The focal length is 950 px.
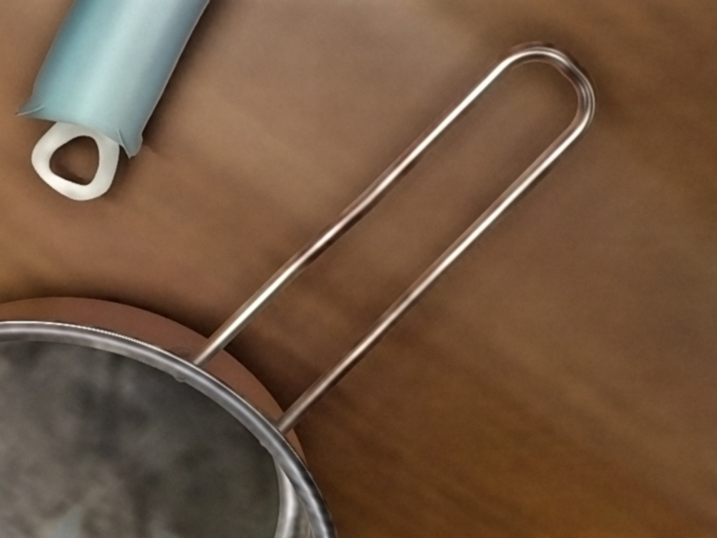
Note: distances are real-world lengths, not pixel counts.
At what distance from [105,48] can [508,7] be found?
2.42 inches

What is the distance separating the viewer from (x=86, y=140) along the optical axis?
6.09 inches

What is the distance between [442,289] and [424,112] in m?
0.031

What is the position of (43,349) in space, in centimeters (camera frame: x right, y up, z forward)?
(-5.7, -1.5, 16.8)

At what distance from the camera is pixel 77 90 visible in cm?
14.1

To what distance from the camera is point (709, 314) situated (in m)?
0.168

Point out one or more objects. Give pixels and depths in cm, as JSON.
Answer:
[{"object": "silver container", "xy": [142, 425], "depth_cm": 17.4}]

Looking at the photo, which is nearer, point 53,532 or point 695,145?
point 695,145

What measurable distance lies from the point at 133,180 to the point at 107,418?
4.6cm

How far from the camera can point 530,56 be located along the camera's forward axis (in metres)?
0.125

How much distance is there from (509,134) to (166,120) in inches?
2.20

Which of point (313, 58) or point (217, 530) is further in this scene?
point (217, 530)

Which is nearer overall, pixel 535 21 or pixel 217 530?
pixel 535 21

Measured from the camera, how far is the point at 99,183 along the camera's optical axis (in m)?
0.151

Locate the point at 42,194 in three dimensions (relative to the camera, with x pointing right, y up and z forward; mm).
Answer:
(-53, 13, 158)

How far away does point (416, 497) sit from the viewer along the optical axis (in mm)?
183

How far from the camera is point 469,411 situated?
0.175 metres

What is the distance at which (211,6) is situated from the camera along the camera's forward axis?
0.481ft
